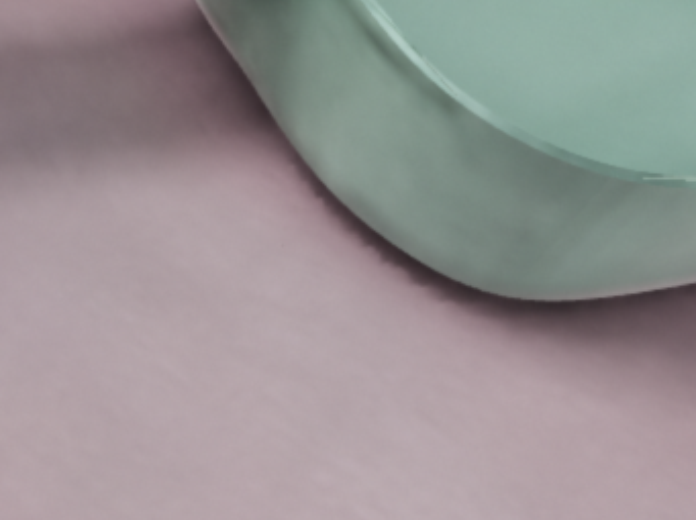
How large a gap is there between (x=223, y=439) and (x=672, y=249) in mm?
63

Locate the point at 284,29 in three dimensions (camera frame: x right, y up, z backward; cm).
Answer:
(-0.8, 3.0, -43.2)

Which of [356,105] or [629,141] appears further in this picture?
[629,141]

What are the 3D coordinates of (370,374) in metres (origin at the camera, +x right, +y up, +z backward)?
(0.003, -0.014, -0.414)

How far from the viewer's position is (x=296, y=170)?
44.1 centimetres

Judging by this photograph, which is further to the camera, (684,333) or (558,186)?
(684,333)

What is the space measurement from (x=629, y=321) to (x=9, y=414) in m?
0.09

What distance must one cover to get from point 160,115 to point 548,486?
0.08 metres

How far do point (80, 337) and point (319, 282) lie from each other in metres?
0.03

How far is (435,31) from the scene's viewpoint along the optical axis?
1.514ft

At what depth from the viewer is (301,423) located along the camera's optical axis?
40.6 cm

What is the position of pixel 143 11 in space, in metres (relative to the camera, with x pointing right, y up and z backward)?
(-0.028, 0.034, -0.459)

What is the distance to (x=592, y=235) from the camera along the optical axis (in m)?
0.41

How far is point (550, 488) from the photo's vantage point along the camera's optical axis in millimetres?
406

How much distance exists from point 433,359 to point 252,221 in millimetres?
32

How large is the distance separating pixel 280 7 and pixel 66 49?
35 mm

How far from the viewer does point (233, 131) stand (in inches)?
17.48

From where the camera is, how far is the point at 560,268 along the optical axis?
0.42m

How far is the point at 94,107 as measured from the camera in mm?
442

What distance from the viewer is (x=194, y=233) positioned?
427 millimetres
